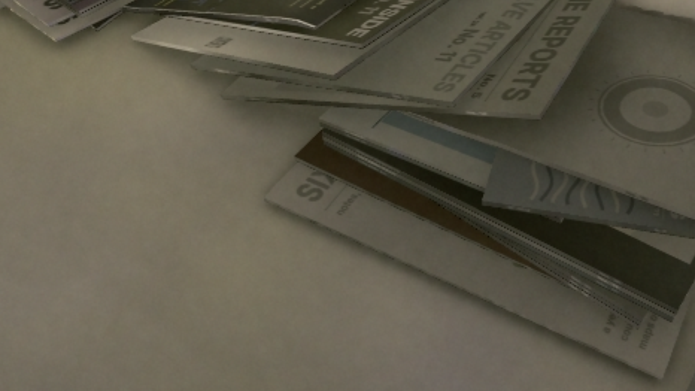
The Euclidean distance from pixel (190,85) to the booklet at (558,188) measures 349 millimetres.
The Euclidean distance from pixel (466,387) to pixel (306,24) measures 301 millimetres.
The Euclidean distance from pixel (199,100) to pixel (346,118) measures 160 millimetres.
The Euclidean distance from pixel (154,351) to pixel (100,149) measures 202 millimetres.
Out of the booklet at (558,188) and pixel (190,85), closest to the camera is the booklet at (558,188).
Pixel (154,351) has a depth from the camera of 465 millimetres.
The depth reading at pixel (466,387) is 434 millimetres.
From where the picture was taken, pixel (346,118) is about 538 millimetres away.
